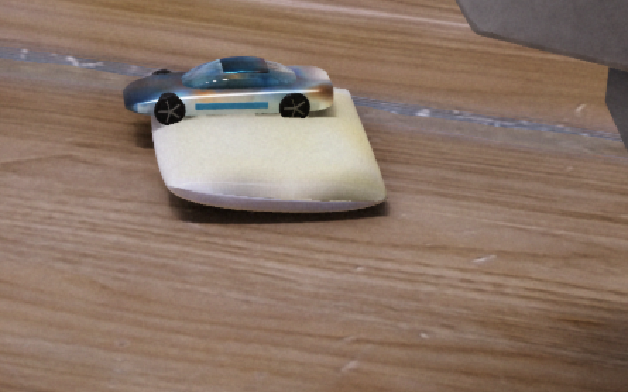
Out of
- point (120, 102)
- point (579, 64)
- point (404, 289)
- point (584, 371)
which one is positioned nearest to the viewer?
point (584, 371)

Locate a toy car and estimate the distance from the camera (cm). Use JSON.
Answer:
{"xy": [273, 86], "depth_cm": 70.6}

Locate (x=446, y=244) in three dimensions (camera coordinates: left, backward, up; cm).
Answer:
(-4.5, -65.4, -1.6)

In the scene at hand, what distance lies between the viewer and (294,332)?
60.0cm

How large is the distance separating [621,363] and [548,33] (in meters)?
0.134

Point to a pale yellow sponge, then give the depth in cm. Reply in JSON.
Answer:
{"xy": [226, 175], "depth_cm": 65.6}

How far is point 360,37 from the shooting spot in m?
0.815

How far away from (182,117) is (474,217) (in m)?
0.113

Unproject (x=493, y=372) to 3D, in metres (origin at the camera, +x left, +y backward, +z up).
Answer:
(-0.054, -0.582, -0.053)

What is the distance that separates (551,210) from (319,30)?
0.590 ft

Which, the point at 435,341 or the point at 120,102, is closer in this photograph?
the point at 435,341

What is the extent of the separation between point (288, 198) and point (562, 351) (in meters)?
0.116

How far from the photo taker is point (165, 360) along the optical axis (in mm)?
582

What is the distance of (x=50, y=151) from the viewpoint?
2.319ft

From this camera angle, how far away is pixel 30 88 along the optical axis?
757mm

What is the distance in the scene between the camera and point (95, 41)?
2.627 feet

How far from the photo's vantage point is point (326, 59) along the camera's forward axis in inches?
31.19

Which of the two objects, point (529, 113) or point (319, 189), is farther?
point (529, 113)

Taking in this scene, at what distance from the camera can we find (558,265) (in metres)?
0.643
